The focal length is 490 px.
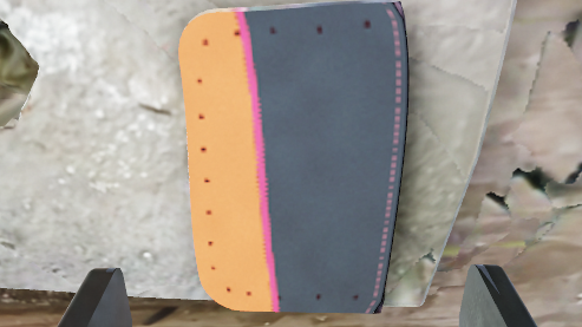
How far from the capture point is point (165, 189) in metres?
0.173

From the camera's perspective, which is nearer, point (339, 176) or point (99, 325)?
point (99, 325)

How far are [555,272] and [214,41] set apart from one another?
0.600 feet

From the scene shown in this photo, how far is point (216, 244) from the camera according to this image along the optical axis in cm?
17.8

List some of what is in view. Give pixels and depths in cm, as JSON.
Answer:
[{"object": "flat leather panel", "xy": [327, 141], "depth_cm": 15.8}]

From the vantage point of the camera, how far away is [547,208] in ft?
0.678

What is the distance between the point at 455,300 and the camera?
9.06 inches

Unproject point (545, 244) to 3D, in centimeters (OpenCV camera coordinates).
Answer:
(11.2, 3.6, 21.5)

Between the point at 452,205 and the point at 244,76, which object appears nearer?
the point at 244,76

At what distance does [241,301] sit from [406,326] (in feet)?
0.314

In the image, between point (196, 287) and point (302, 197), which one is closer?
point (302, 197)

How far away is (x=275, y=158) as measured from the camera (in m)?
0.162

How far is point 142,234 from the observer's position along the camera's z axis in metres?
0.181

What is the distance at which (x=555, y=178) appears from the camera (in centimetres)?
20.0

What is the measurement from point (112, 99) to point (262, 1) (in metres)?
0.057

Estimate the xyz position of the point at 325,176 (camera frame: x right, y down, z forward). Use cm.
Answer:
(1.1, 0.4, 16.4)

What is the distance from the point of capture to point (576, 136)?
0.191 meters

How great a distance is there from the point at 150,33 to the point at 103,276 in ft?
0.247
